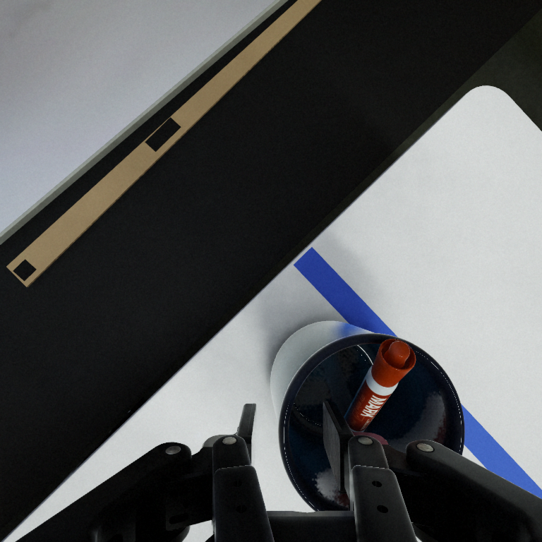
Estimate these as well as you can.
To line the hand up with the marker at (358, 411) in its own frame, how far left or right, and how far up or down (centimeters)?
4.7 centimeters to the right, then 1.2 centimeters down
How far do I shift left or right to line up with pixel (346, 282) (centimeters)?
5.4 centimeters to the right
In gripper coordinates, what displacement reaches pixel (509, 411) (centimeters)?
19.7 centimeters to the right, then 3.9 centimeters down, then 11.1 centimeters forward
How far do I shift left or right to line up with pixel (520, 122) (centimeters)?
22.0 centimeters to the right
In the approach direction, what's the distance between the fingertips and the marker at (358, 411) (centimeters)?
4.3 centimeters
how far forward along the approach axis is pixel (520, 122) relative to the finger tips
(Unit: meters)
0.113 meters
